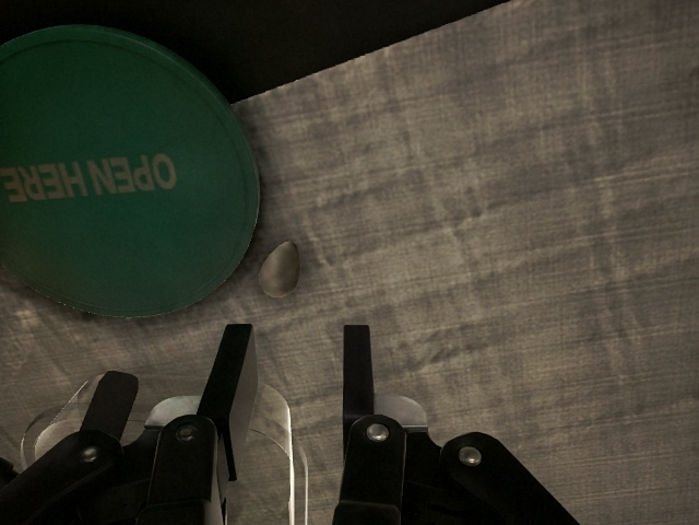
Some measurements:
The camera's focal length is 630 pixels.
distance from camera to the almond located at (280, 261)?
0.189 m
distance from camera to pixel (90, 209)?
0.183 m
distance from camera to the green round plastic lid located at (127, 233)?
0.187 m
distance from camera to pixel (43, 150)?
0.175 m
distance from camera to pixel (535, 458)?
0.239 m
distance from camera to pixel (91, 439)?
0.128 m
